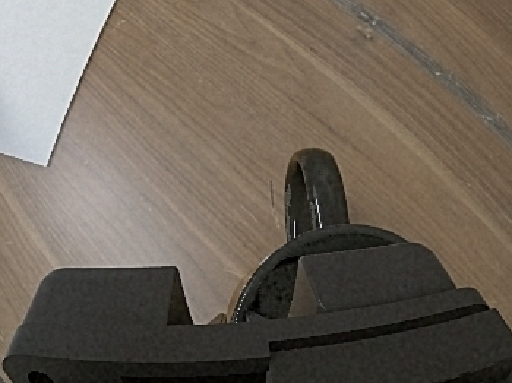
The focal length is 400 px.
How far must the arm move sideways so the gripper is aligned with the white paper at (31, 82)?
Answer: left 18.2 centimetres
Would you say the end effector should go up or down, in its camera view, to point directly at the white paper?
Answer: up
How much more forward travel do the fingers need to be level with the white paper?
Answer: 24.0 centimetres
